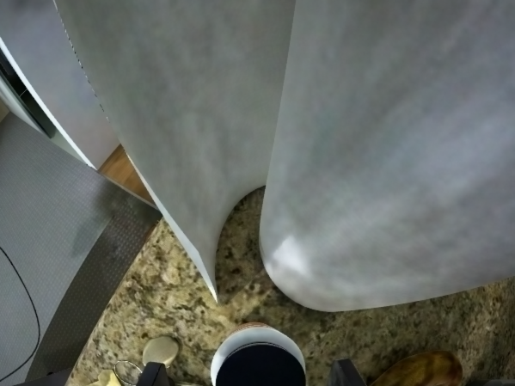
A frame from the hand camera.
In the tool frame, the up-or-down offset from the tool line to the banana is 0.076 m down.
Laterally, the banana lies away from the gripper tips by 0.133 m to the right.
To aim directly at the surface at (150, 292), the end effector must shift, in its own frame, down.
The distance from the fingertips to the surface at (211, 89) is 0.126 m.
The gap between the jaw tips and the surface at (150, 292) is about 0.145 m.
